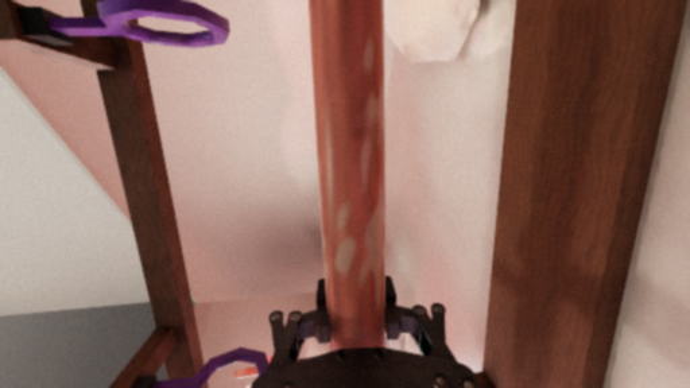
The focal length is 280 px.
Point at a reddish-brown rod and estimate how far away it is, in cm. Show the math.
Location: (360, 165)
Opposite edges: (318, 175), (385, 175)
Apparent span = 385 - 318 = 67 px
Physical span: about 3.1 cm
Depth = focal length * physical span / apparent span = 280 * 3.1 / 67 = 13.0 cm
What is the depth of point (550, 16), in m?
0.17
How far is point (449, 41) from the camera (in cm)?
27.6
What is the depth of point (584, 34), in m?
0.14
